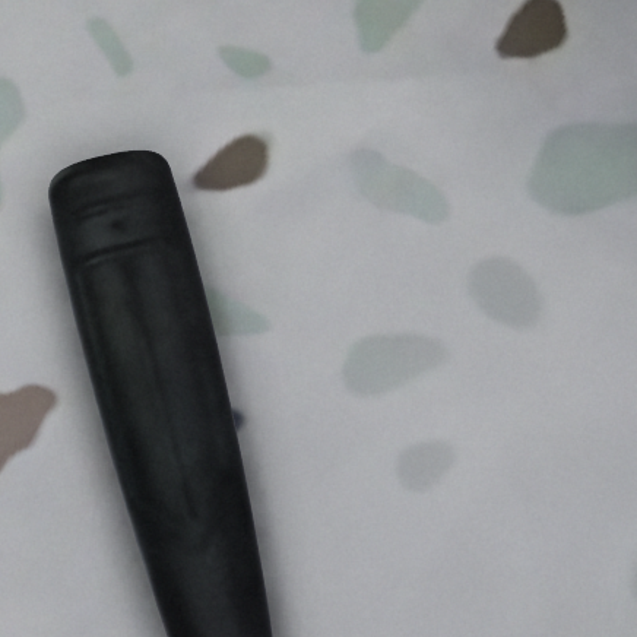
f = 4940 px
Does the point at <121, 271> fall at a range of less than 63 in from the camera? yes
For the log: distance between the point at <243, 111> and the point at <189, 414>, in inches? 2 in
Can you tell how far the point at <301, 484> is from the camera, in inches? 27 in
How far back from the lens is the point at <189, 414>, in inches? 26 in
